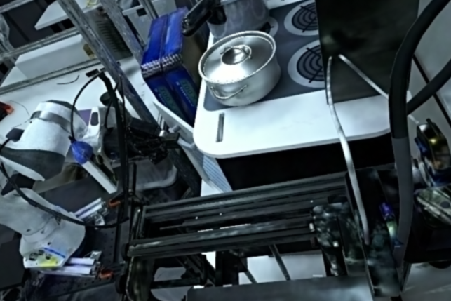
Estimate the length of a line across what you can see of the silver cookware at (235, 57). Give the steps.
Physical span ≈ 12.0 cm
Opposite edges: (200, 75), (274, 38)
Apparent span = √((274 − 200)² + (75 − 38)²) = 83 px
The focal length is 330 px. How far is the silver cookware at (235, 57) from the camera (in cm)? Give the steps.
Depth = focal length × physical span ÷ apparent span = 330 × 12.0 ÷ 83 = 47.7 cm
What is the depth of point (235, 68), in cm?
48.2
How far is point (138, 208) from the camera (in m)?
0.515
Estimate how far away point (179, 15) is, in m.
1.629
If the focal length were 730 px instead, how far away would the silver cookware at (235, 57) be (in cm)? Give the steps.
Depth = focal length × physical span ÷ apparent span = 730 × 12.0 ÷ 83 = 105.5 cm
